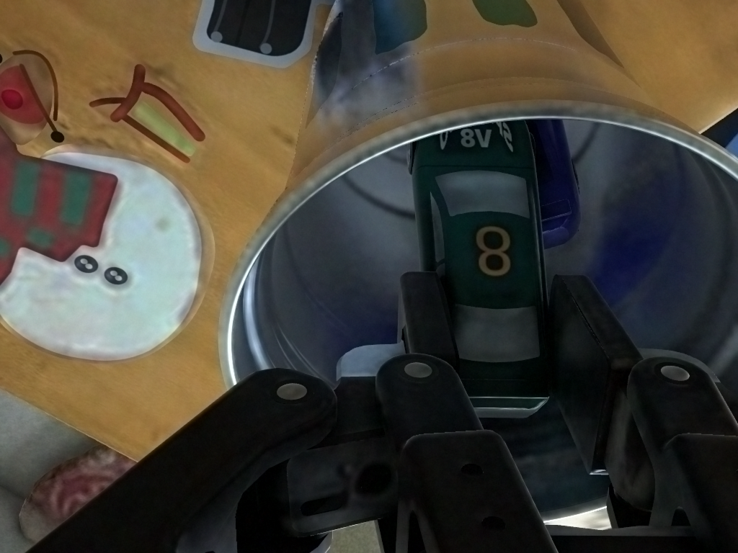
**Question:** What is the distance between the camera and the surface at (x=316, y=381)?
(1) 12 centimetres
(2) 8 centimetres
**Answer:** 1

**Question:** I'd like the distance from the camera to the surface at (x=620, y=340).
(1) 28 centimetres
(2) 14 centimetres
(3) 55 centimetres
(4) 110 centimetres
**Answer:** 2

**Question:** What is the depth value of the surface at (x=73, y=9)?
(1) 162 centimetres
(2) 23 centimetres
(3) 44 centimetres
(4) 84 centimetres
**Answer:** 2

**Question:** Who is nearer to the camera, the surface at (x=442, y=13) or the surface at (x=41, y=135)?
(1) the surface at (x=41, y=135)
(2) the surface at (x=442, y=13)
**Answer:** 2

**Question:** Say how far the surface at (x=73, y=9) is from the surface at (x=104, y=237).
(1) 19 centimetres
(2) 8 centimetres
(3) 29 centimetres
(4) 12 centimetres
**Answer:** 2

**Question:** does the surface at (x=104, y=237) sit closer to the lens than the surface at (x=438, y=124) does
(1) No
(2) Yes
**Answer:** 1

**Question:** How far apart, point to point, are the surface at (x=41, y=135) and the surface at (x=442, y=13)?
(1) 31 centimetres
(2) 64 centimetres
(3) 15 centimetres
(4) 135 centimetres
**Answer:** 3

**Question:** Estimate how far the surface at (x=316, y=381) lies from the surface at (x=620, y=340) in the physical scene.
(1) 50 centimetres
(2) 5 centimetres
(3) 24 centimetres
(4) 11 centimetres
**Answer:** 2

